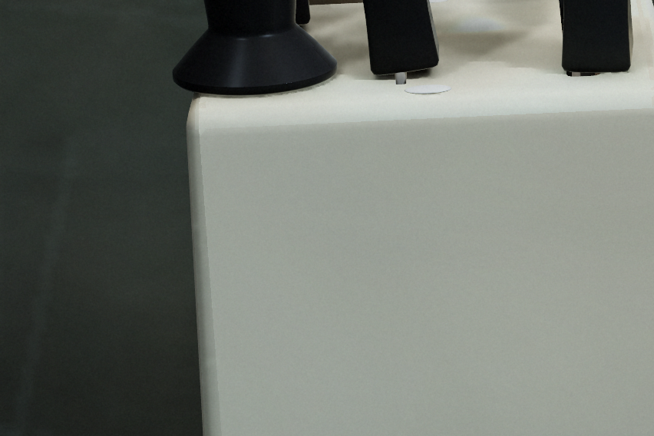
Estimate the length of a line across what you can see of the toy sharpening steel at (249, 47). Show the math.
Actual size ≈ 1.9 cm
Opposite edges: (190, 47), (323, 47)
Size in pixels = 323 - 190 = 133 px
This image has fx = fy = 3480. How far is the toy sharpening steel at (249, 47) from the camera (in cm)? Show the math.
Distance = focal length * actual size / size in pixels = 3480 * 1.9 / 133 = 49.7 cm
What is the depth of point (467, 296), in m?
0.503
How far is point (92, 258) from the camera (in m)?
0.659
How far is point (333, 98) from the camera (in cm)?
49.7
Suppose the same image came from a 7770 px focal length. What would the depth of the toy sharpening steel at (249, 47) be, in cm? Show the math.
Distance = focal length * actual size / size in pixels = 7770 * 1.9 / 133 = 111.0 cm
